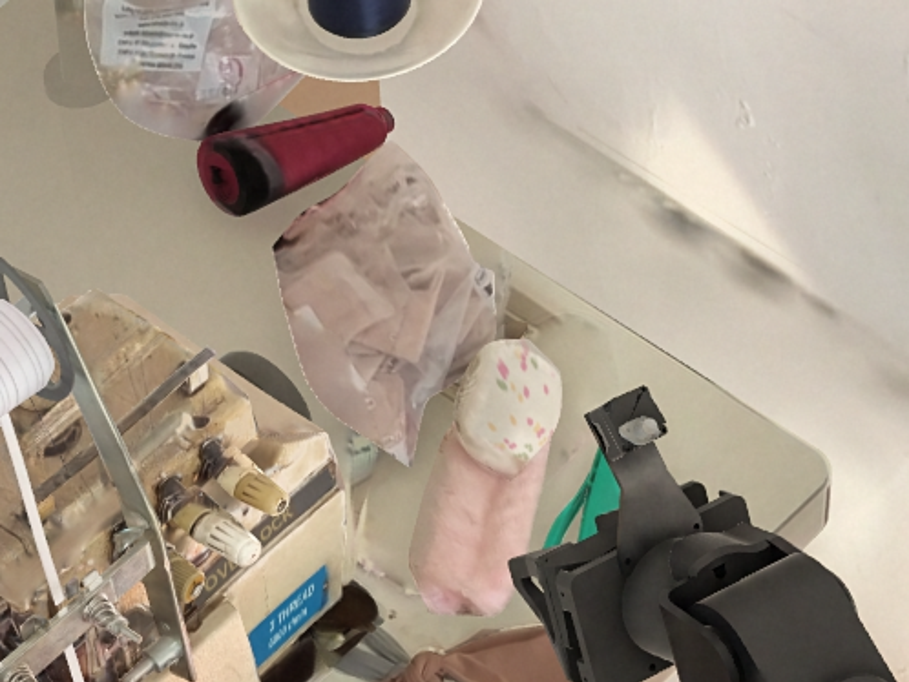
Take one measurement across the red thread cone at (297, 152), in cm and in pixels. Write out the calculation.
Real size ~ 3.6 cm
Edge pixels: (290, 118), (304, 186)
Size in the image = sqrt((304 - 290)**2 + (186 - 118)**2) = 69 px
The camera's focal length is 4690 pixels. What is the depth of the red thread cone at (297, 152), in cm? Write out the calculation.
Distance = focal length * real size / size in the image = 4690 * 3.6 / 69 = 244.7 cm
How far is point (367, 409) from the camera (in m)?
2.381
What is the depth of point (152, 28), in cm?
242.7
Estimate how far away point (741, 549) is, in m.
2.151
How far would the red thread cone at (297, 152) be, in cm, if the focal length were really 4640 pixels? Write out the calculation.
Distance = focal length * real size / size in the image = 4640 * 3.6 / 69 = 242.1 cm
